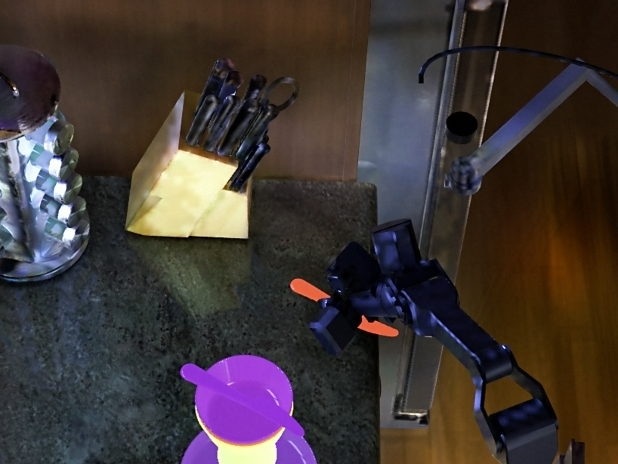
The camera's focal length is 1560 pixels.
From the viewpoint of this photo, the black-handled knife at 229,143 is 2.15 meters away.
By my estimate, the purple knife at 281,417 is 1.89 meters from the camera.
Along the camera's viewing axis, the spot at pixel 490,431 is 1.84 meters out.
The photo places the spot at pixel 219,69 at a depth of 2.09 meters.
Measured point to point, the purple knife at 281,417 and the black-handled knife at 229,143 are 0.44 meters apart.
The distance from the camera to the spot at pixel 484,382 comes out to 1.86 meters.
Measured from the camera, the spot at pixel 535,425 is 1.83 meters away.
